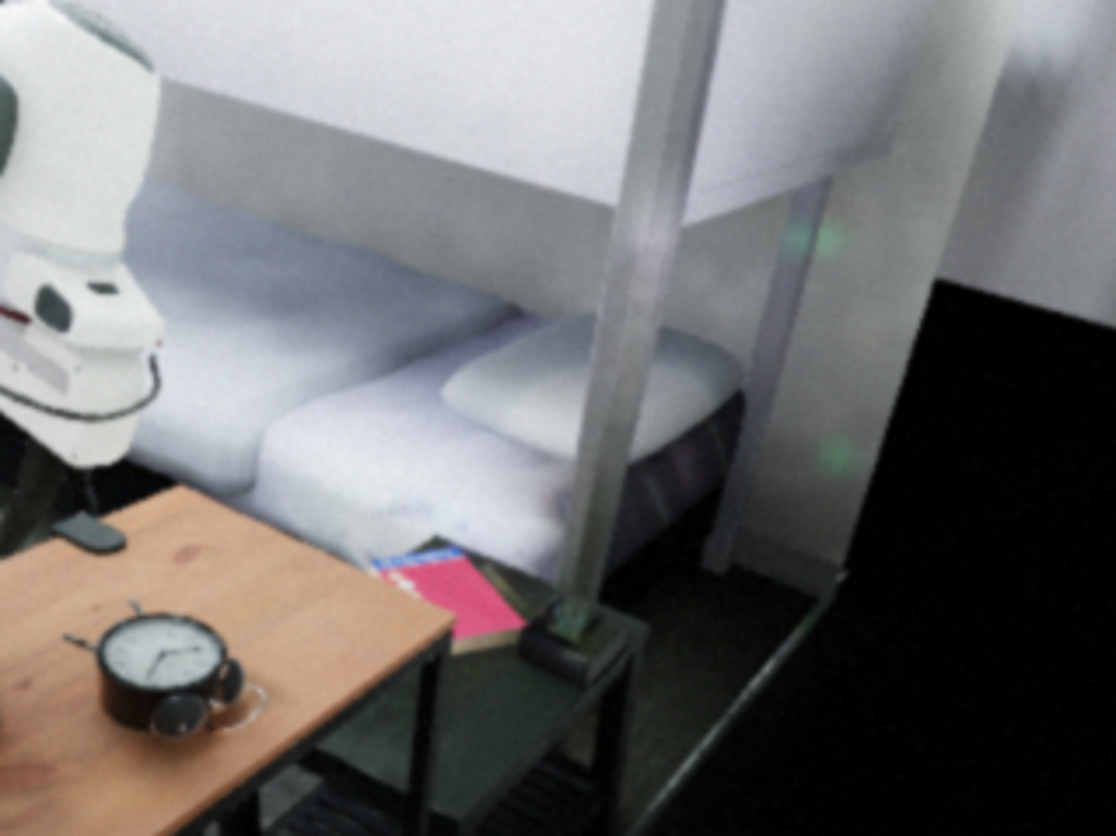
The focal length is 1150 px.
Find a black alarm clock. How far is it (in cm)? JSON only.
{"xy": [166, 694], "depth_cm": 83.3}
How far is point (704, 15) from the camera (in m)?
1.300
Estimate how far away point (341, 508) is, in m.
1.902
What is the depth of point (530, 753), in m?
1.364
